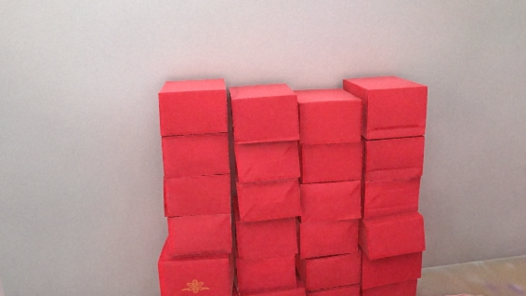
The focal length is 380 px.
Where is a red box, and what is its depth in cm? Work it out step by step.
Position in the image: (264, 236)
Edge pixels: (235, 228), (295, 221)
Size in pixels = sqrt((295 - 235)**2 + (228 - 221)**2) = 60 px
Physical size ~ 6.7 cm
Depth = focal length * physical size / size in pixels = 380 * 6.7 / 60 = 42.4 cm
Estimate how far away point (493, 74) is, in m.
0.478
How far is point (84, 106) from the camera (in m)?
0.430
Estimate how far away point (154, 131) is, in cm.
44.6
